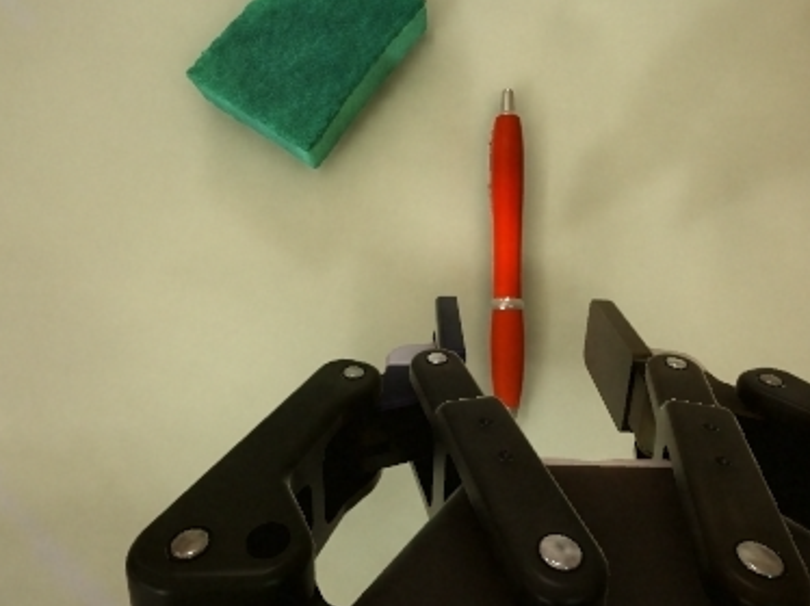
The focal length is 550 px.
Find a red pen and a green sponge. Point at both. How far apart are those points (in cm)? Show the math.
Red pen: at (510, 286), depth ≈ 20.5 cm
Green sponge: at (293, 42), depth ≈ 21.4 cm
Gap across the image ≈ 12.6 cm
Depth gap = 21.4 - 20.5 = 0.9 cm
Distance = √(gap across the image² + depth gap²) = √(12.6² + 0.9²) = 12.6 cm
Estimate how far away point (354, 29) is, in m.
0.216
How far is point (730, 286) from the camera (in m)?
0.219
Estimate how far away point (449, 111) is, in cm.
23.3
